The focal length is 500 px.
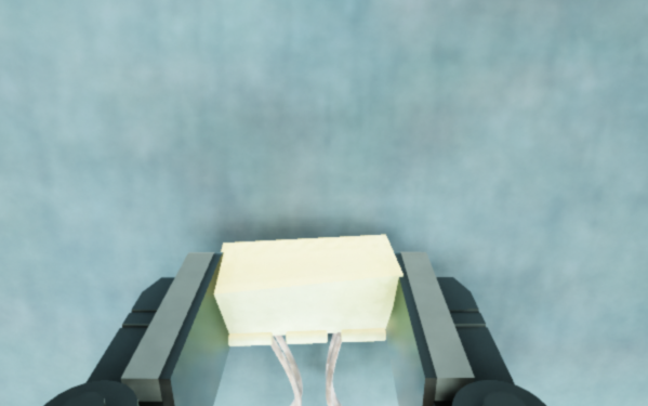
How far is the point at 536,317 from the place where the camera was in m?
0.126

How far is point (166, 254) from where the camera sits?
0.392 feet

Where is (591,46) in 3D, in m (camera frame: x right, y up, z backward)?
(0.054, 0.032, -0.100)

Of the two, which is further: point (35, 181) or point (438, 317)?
point (35, 181)

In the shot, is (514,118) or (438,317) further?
(514,118)

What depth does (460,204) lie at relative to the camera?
11.4 cm

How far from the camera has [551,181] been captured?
0.366 feet

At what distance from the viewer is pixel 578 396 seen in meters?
0.137

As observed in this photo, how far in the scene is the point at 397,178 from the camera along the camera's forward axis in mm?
111

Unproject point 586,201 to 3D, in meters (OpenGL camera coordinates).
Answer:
(0.060, 0.000, -0.113)

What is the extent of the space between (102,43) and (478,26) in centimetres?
7.6

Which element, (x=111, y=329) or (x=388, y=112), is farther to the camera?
(x=111, y=329)

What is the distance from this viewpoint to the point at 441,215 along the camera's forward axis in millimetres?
115

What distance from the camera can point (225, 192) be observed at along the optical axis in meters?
0.113

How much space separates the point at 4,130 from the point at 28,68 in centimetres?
1.5

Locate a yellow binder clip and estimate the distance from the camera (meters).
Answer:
(279, 302), 0.094 meters

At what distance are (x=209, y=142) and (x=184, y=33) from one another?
23 millimetres

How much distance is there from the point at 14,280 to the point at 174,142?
0.183ft
